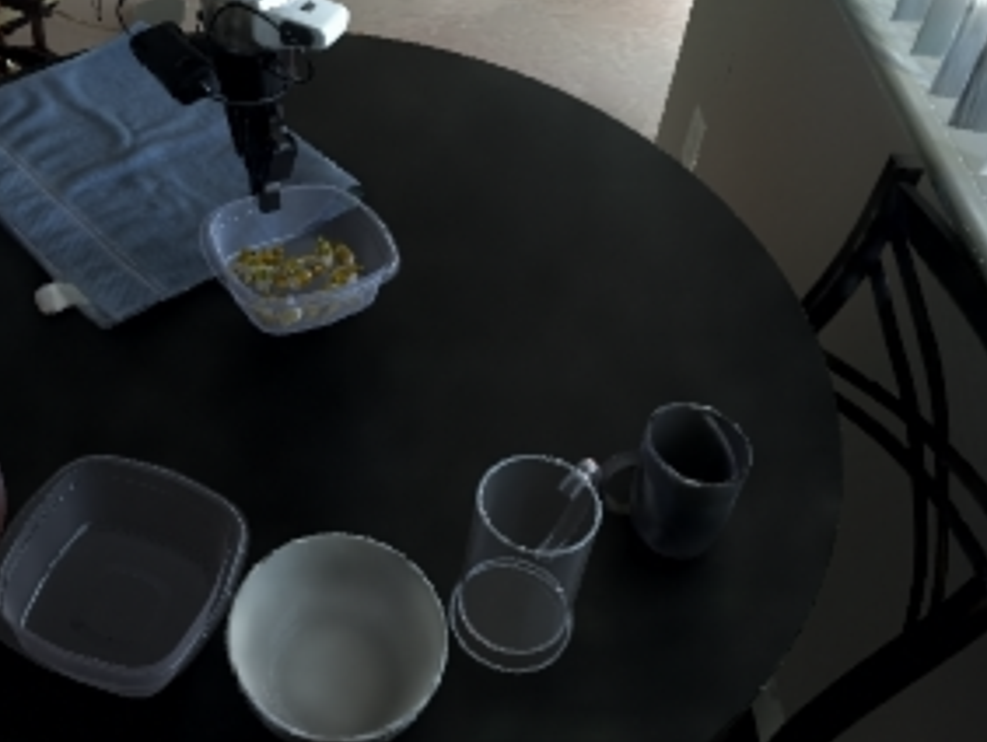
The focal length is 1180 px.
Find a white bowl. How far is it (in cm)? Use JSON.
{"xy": [341, 642], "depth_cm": 90.6}
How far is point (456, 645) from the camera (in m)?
0.922
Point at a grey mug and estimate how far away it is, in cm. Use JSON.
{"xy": [666, 502], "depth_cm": 94.7}
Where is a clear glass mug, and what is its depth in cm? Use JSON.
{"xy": [533, 558], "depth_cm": 81.0}
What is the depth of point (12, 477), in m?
1.006
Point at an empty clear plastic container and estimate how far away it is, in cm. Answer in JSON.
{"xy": [124, 614], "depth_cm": 91.7}
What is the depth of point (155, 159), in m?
1.334
